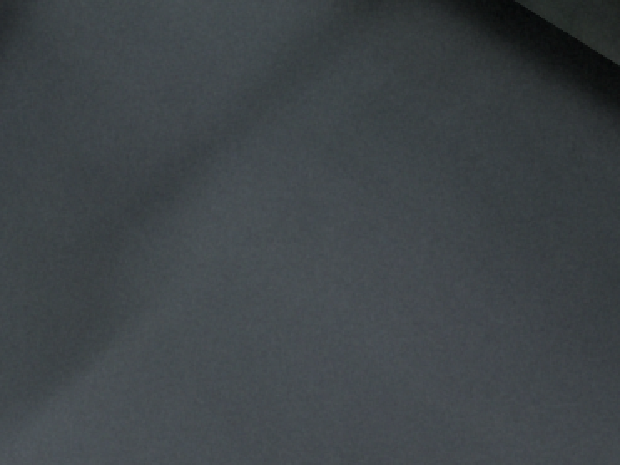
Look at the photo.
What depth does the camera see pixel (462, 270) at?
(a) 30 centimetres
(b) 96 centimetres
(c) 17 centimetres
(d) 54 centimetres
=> a
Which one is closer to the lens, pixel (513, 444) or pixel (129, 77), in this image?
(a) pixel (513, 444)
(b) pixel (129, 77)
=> a
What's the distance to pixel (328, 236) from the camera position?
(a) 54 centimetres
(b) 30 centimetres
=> b
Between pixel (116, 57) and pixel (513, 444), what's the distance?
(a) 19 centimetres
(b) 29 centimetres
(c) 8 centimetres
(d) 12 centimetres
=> d
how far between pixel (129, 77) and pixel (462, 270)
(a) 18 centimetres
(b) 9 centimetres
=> b
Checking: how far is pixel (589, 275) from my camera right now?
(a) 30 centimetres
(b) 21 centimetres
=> a
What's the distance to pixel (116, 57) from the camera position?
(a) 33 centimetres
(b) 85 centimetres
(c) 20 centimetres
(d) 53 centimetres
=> a
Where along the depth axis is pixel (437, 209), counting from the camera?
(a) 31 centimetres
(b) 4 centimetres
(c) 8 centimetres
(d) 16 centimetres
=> a
